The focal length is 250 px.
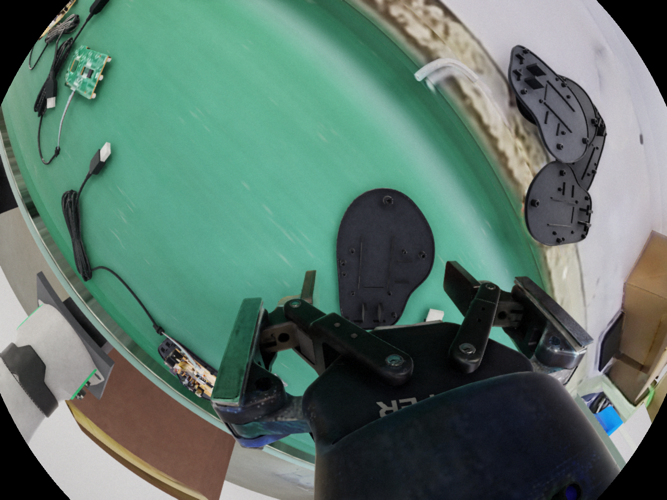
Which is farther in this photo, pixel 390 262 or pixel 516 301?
pixel 390 262

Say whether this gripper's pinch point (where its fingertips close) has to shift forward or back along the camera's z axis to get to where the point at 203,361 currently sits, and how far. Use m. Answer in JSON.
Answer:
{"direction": "forward", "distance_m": 0.049}

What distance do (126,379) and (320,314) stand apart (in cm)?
64.3

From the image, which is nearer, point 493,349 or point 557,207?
point 493,349

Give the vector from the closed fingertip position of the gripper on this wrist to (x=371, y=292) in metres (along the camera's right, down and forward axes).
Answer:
(-0.004, 0.018, 0.015)

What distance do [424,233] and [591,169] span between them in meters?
0.203

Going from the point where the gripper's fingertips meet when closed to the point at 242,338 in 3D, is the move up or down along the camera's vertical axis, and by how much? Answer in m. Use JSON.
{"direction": "down", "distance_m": 0.018}

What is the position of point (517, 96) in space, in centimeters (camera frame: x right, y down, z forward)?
(12.4, -10.4, 11.4)

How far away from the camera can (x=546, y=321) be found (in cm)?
7.8

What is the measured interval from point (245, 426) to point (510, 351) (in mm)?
94

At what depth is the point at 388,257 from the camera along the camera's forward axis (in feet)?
0.576

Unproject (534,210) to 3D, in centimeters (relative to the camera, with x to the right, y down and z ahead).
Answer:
(15.2, -3.0, 14.5)

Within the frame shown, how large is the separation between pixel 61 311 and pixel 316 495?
43.3cm

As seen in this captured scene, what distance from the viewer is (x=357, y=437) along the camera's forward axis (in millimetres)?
39

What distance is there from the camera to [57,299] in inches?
7.99

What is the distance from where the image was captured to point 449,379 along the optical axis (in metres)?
0.066

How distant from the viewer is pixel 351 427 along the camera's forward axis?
0.055 metres

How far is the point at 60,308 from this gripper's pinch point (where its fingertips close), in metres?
0.445

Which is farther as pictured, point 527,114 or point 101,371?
point 101,371

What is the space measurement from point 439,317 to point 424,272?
0.140 ft

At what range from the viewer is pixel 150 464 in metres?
0.297

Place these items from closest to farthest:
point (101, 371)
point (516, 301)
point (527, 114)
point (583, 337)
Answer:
point (583, 337) < point (516, 301) < point (527, 114) < point (101, 371)

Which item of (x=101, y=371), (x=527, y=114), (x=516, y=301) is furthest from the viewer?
(x=101, y=371)

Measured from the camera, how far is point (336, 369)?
76 millimetres

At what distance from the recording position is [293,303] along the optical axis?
0.368 feet

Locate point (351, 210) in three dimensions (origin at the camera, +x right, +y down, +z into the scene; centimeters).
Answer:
(1.2, -2.6, 16.4)

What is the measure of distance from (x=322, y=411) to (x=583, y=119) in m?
0.282
